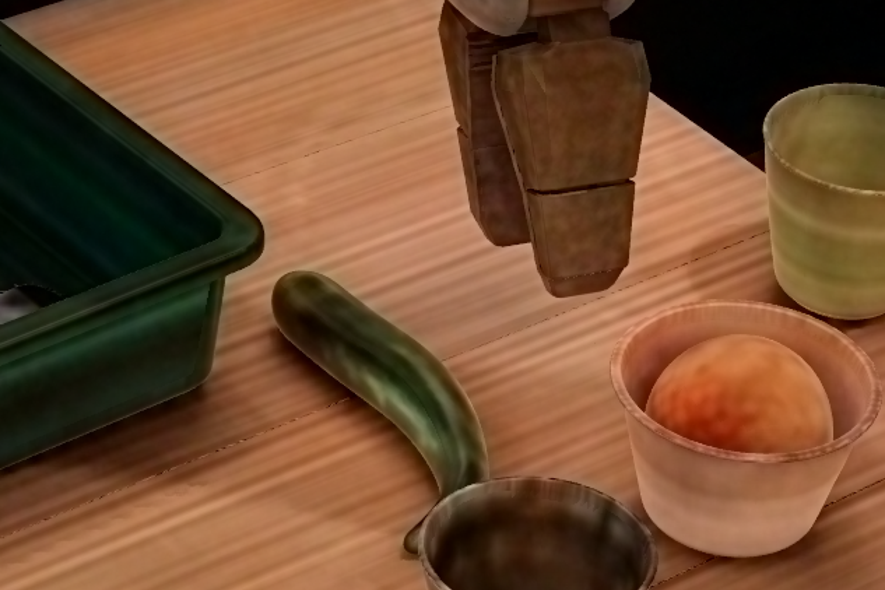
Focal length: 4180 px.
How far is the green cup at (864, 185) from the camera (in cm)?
167.9
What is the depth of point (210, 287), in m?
1.522
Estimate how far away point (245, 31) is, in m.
1.768
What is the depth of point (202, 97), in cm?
172.3
